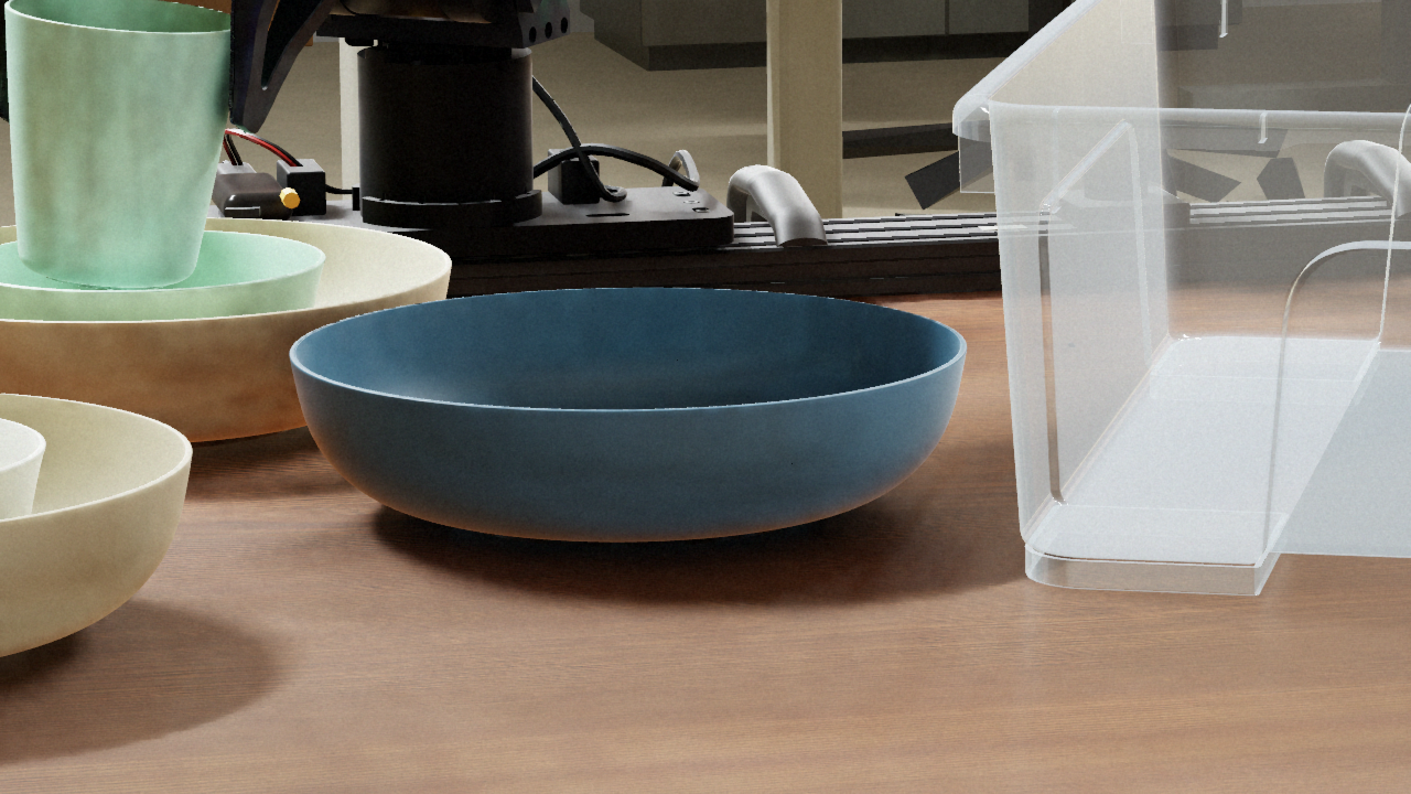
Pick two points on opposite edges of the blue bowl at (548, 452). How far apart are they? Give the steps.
True size ≈ 18.8 cm
Edge pixels: (304, 417), (951, 417)
Size in pixels = 951 - 304 = 647 px
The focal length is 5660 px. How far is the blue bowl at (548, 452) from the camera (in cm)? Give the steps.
Distance = focal length * true size / size in pixels = 5660 * 18.8 / 647 = 164.5 cm
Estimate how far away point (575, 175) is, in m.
2.05
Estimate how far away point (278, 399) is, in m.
1.76
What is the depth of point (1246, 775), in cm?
138.3
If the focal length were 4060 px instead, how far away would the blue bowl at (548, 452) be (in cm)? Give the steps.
Distance = focal length * true size / size in pixels = 4060 * 18.8 / 647 = 118.0 cm
